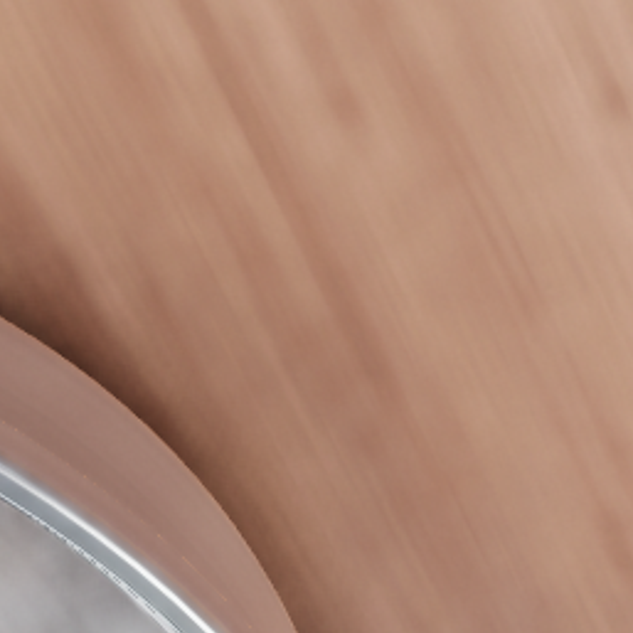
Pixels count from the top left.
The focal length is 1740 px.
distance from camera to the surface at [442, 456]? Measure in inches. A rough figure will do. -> 4 in
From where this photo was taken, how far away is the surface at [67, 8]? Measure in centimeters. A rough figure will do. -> 10 cm
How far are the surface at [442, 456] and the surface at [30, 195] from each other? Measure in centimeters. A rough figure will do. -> 3 cm
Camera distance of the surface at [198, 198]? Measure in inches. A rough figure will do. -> 4 in
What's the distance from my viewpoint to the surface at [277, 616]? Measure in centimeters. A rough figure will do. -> 10 cm
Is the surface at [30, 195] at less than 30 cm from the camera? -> yes
